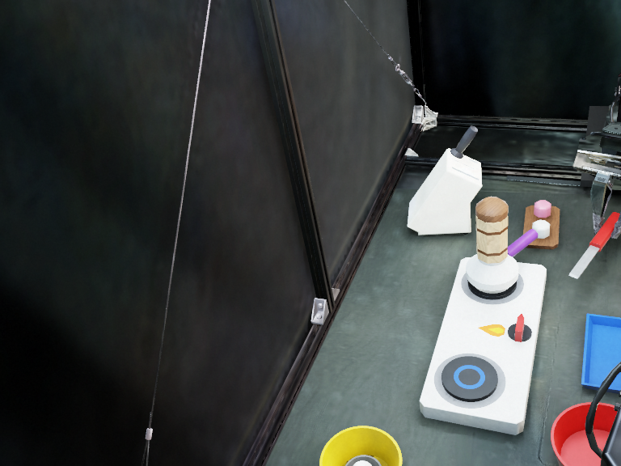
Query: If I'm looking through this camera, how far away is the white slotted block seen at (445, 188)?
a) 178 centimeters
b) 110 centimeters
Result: b)
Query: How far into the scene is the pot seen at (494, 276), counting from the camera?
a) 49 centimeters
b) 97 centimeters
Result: b)
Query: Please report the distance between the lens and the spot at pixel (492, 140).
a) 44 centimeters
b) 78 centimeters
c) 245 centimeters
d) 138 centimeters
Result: d)
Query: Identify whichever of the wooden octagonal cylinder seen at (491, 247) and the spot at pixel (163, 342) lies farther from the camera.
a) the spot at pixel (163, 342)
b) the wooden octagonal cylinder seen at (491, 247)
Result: b)
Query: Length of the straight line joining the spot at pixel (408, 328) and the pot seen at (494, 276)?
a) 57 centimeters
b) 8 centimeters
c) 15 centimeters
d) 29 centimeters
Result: c)
